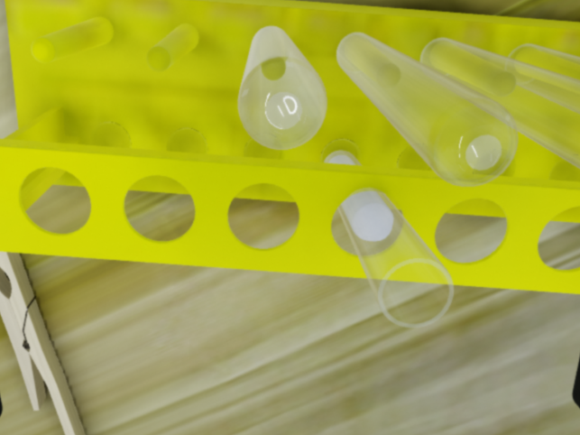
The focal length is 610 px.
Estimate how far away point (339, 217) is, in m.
0.278
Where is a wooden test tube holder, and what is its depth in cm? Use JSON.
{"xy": [34, 353], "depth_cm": 30.4}
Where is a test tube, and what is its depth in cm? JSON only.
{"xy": [368, 225], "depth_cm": 14.7}
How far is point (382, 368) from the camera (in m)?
0.317
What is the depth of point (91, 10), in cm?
22.7
